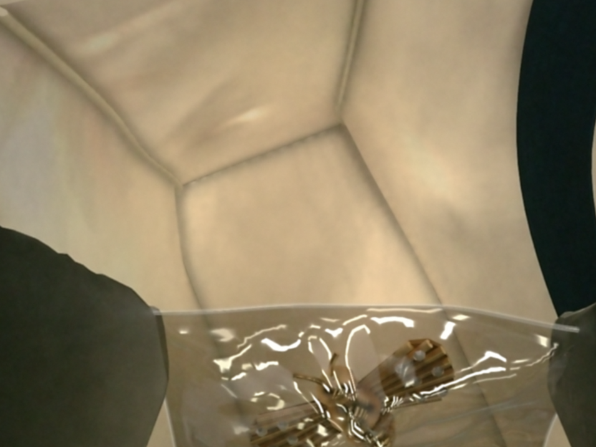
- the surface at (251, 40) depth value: 0.253 m
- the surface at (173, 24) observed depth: 0.208 m
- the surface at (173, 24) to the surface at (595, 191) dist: 0.181 m
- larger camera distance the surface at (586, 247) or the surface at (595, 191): the surface at (595, 191)
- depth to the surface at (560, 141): 0.189 m
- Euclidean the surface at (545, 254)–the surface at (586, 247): 0.021 m
